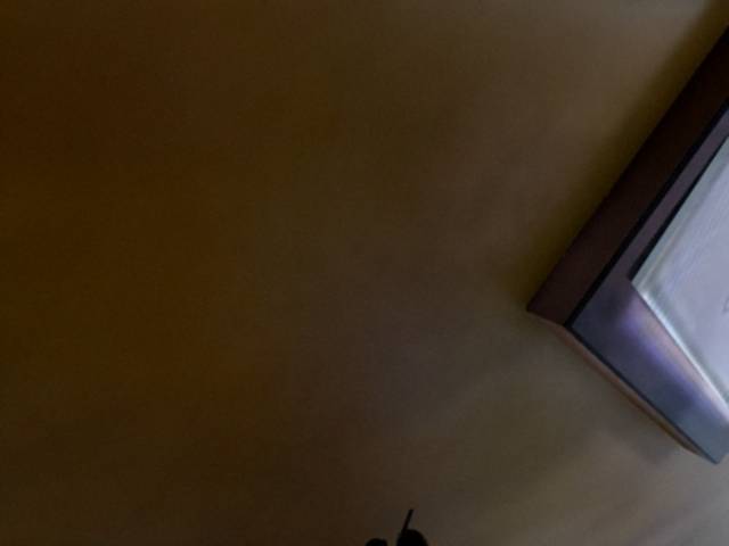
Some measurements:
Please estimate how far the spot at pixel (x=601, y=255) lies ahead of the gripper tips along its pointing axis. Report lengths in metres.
0.045 m
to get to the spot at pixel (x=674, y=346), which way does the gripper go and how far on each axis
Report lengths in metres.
right by 0.080 m, then up by 0.004 m, then forward by 0.063 m
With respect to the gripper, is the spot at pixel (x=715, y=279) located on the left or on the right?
right
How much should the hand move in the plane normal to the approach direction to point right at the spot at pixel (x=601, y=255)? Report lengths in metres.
right by 0.047 m, then up by 0.039 m
